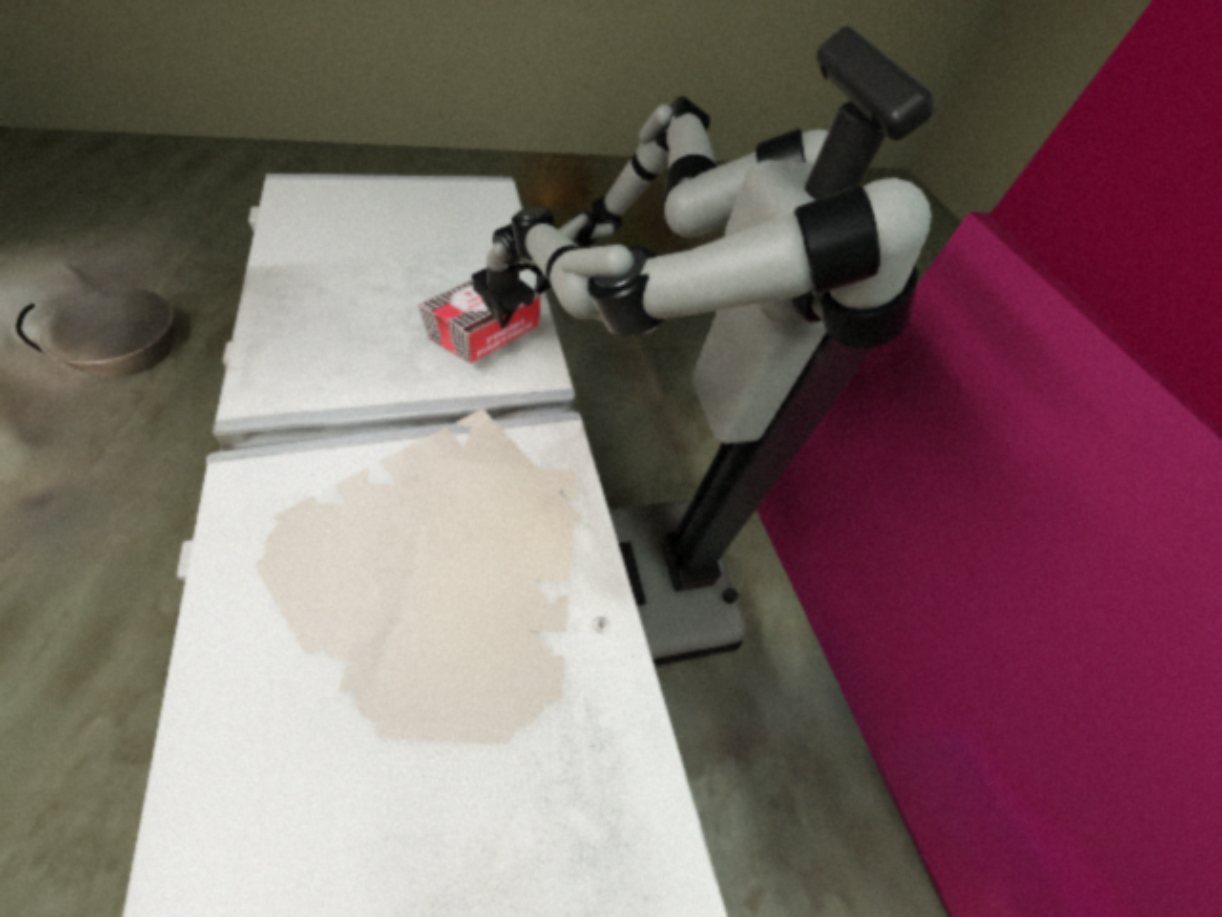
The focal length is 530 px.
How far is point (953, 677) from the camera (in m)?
1.248
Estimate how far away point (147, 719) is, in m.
1.354
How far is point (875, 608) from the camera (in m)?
1.467
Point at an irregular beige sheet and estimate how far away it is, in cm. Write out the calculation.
Position in the image: (503, 530)
Edge pixels: (446, 741), (471, 462)
Apparent size = √((471 − 446)² + (741 − 462)²) = 280 px
Real size ≈ 43.1 cm
Depth = focal length × real size / apparent size = 530 × 43.1 / 280 = 81.6 cm
